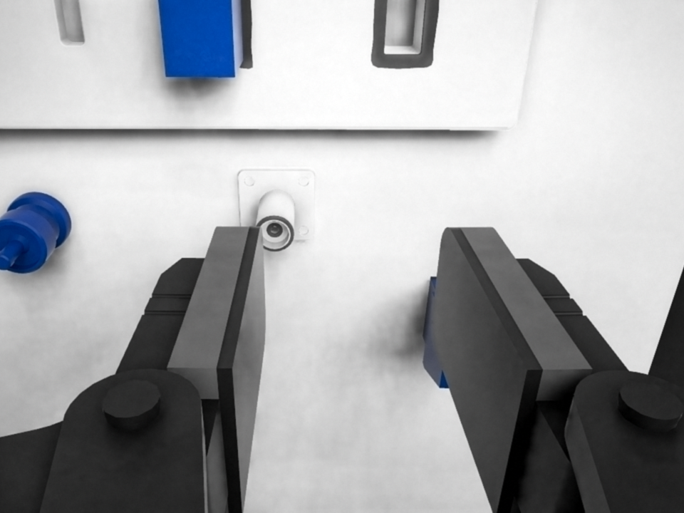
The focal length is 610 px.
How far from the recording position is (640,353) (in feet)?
0.558

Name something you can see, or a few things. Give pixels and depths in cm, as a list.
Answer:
- small blue cylindrical connector [35,213]: 13.1 cm

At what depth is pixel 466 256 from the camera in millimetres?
84

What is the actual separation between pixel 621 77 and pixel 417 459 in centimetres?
11.7

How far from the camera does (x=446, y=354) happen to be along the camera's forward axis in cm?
9.5

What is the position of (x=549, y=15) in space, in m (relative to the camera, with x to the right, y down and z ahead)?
(0.042, -0.049, 0.128)

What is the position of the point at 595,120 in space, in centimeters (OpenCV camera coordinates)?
(5.6, -3.0, 13.9)

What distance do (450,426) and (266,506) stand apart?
2.51 inches

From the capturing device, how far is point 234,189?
0.464 feet

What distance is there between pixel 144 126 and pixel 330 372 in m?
0.082

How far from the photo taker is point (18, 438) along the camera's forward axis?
2.23 inches

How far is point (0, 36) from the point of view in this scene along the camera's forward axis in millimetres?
115

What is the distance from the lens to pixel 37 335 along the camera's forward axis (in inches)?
6.18

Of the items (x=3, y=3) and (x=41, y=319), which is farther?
(x=41, y=319)

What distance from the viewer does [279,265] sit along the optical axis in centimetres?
15.1

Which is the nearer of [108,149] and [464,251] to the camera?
[464,251]

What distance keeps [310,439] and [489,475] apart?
11.1 cm

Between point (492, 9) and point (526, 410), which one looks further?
point (492, 9)
